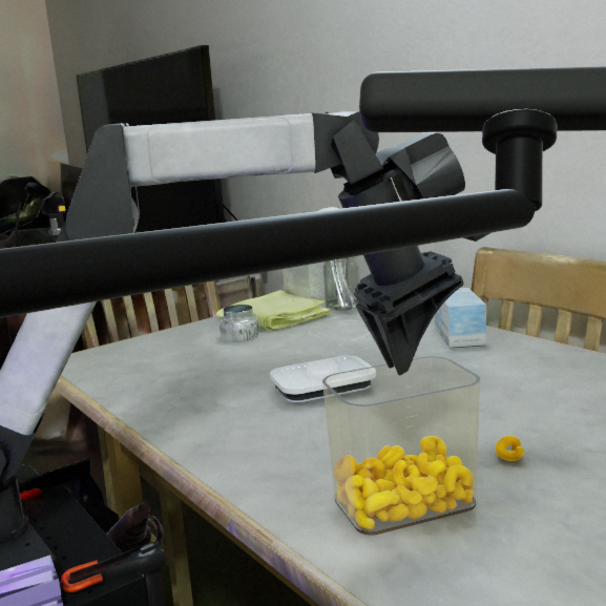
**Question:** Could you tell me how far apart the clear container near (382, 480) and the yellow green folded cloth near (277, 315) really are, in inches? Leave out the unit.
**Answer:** 31.4

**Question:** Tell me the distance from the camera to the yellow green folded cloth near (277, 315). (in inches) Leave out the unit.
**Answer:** 59.7

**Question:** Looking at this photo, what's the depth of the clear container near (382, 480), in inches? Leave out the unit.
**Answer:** 29.4

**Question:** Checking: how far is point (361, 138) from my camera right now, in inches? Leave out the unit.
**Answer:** 27.1

